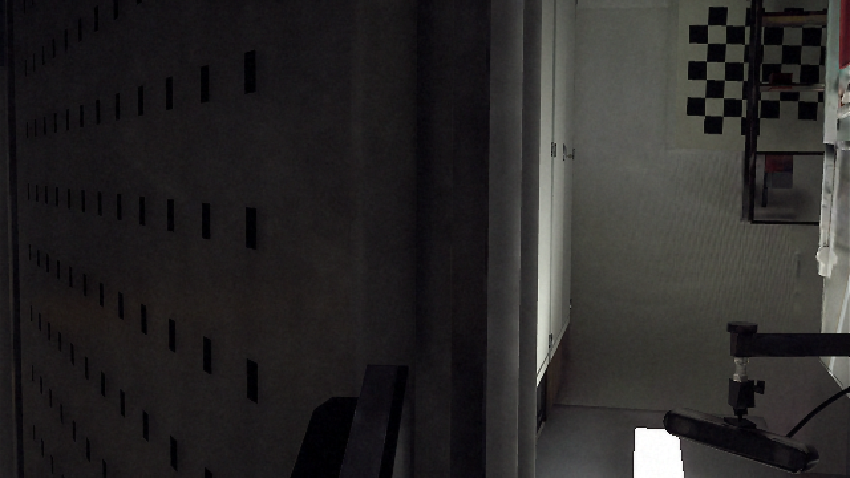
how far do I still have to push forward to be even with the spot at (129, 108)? 19.6 centimeters.
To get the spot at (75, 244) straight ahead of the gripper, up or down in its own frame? Down.
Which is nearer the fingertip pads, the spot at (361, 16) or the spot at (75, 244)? The spot at (361, 16).
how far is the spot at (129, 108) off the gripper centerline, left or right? Left 15.6 centimeters.
